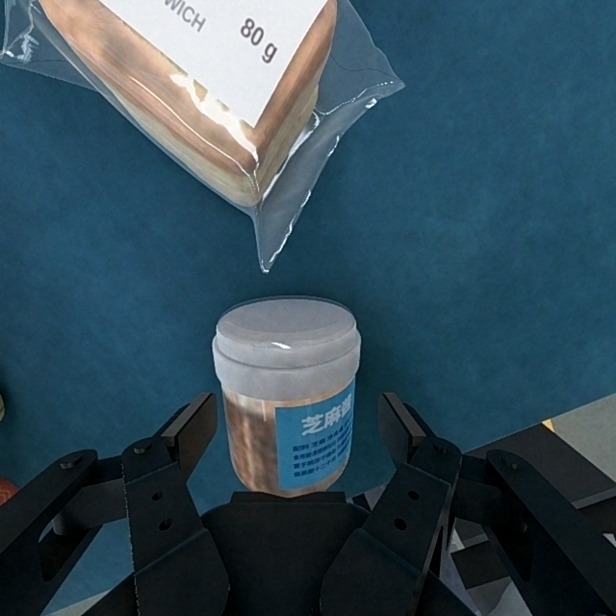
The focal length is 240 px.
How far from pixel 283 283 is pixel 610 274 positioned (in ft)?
0.68

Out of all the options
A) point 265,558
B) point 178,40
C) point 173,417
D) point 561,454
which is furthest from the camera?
point 561,454

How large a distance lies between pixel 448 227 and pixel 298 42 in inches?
4.62

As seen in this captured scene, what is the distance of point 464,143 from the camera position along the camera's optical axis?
0.439 ft

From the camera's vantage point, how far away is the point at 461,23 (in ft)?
0.39

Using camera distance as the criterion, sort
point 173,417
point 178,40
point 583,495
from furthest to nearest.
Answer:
1. point 583,495
2. point 173,417
3. point 178,40

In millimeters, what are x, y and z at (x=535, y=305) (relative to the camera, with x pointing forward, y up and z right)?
(159, 2, 150)

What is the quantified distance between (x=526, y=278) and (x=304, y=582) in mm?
190

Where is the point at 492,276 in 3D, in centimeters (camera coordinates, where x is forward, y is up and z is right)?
(15.4, 2.0, 11.7)

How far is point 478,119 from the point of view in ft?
0.43

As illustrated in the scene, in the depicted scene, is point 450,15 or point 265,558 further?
point 450,15

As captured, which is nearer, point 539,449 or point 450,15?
point 450,15

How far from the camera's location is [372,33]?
0.397 ft

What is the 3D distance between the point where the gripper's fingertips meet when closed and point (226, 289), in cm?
8.5

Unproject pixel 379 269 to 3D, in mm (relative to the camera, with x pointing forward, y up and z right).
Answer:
(154, 25, 46)

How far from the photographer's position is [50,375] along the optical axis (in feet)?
0.59

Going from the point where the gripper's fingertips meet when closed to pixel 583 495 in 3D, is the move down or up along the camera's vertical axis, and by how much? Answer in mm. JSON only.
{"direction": "down", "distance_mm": 110}

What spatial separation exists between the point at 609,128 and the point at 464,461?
19.1cm

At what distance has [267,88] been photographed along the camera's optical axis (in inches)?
3.12

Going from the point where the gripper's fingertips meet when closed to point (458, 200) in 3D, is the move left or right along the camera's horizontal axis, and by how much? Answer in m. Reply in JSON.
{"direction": "right", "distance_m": 0.094}

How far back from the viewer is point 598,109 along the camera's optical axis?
0.421 feet

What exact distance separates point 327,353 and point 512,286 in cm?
14.0

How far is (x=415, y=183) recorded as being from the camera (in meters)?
0.14

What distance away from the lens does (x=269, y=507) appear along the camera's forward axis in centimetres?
6.2

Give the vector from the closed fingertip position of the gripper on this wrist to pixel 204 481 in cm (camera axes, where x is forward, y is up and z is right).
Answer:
(7.5, -9.6, -8.4)

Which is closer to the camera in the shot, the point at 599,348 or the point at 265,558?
the point at 265,558

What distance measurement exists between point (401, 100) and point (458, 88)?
0.097ft
